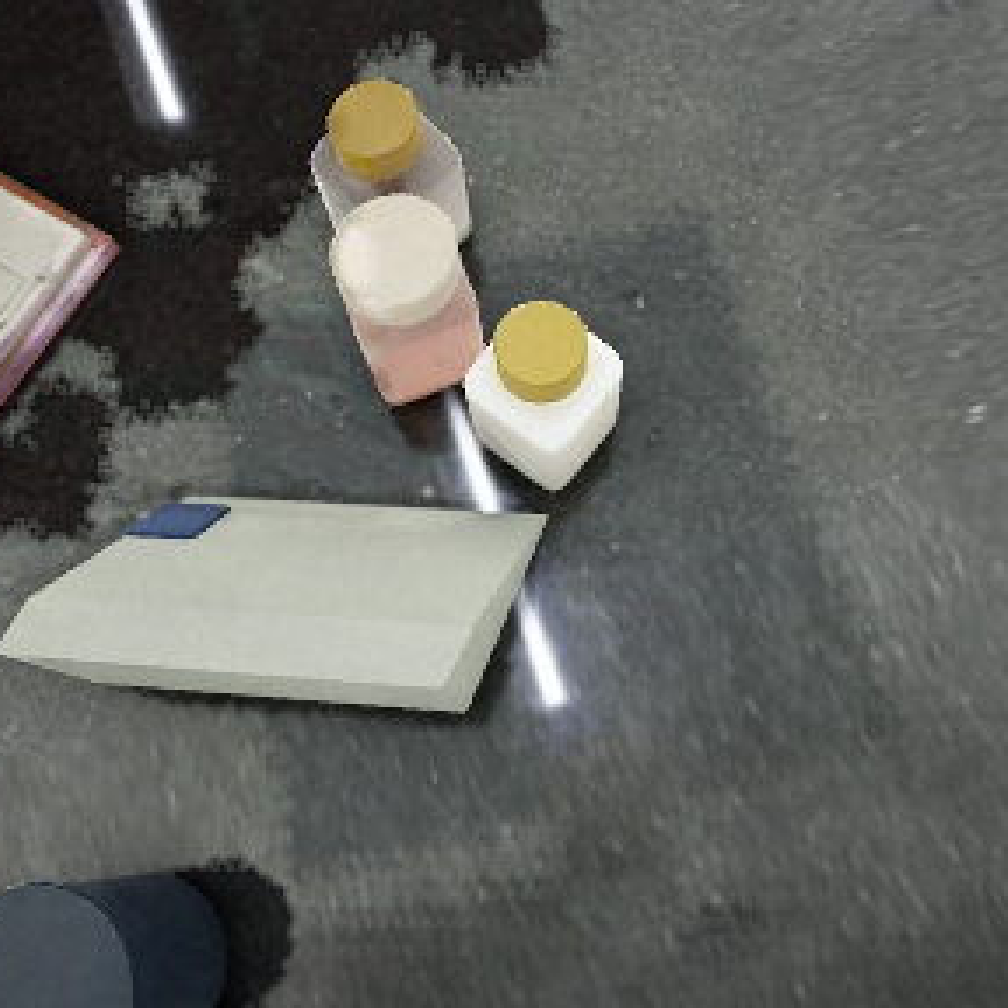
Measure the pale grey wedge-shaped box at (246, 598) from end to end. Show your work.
Physical size: about 13.0 cm
Opposite edges: (49, 587), (506, 613)
Size in pixels = sqrt((506 - 49)^2 + (613 - 587)^2) = 458 px
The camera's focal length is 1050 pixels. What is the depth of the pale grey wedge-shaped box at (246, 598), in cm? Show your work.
Distance from the camera = focal length * physical size / size in pixels = 1050 * 13.0 / 458 = 29.8 cm
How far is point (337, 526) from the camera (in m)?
0.34
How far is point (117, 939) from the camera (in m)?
0.25
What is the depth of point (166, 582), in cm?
30.1
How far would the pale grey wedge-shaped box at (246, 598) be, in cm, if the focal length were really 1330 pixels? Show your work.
Distance from the camera = focal length * physical size / size in pixels = 1330 * 13.0 / 458 = 37.8 cm
